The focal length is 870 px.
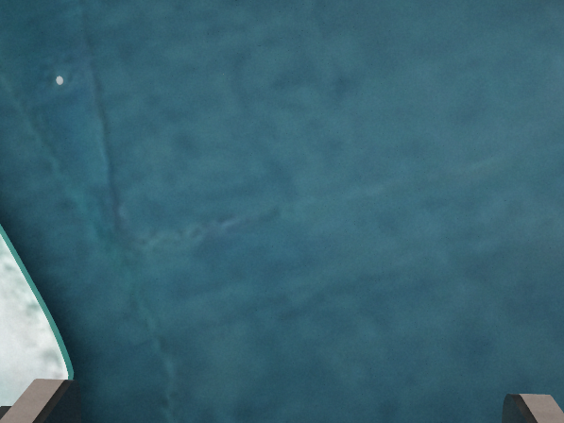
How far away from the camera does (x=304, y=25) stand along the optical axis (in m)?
0.231

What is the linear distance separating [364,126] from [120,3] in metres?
0.076

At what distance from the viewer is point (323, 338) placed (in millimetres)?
211

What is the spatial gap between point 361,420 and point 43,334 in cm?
7.7

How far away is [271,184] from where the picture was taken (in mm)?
222

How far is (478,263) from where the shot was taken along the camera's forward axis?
8.35 inches

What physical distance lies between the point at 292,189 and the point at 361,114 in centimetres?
2.6

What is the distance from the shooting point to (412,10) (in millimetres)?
229

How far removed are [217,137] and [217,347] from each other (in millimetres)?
55

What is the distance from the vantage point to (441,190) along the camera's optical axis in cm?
21.7

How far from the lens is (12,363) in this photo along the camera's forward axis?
187 mm

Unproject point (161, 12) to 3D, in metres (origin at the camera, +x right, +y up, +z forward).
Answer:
(-0.033, 0.054, 0.236)

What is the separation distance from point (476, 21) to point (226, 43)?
0.066 metres

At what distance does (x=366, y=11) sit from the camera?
230 mm

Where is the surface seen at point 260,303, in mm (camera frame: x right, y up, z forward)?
(-5, -23, 215)

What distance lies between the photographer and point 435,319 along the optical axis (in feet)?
0.689

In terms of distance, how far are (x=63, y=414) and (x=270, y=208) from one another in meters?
0.094

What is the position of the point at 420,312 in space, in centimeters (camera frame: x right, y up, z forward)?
(3.4, -2.4, 21.1)
